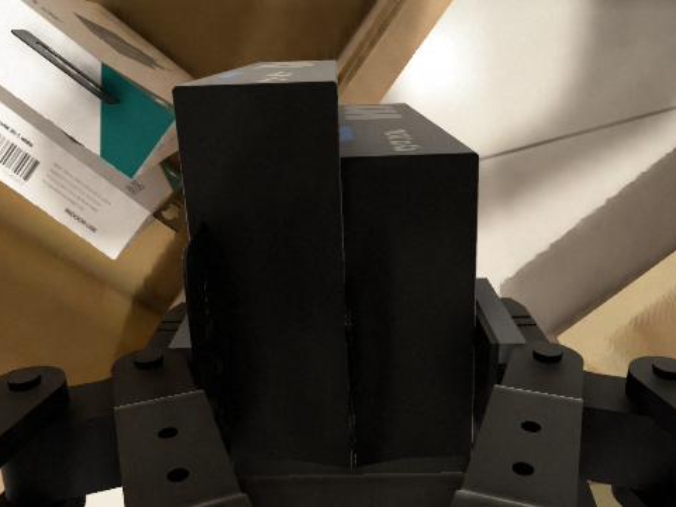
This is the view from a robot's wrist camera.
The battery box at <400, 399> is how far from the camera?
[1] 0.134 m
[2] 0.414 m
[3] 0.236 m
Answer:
[1]
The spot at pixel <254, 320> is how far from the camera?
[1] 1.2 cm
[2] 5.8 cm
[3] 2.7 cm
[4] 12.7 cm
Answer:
[4]
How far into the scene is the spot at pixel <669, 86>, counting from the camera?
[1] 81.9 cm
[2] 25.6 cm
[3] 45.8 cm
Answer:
[3]
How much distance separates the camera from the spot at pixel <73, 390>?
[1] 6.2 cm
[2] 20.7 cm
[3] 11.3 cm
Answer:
[3]
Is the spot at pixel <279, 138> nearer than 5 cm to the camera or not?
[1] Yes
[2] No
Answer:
[2]
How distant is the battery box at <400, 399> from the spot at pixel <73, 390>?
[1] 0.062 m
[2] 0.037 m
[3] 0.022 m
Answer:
[1]
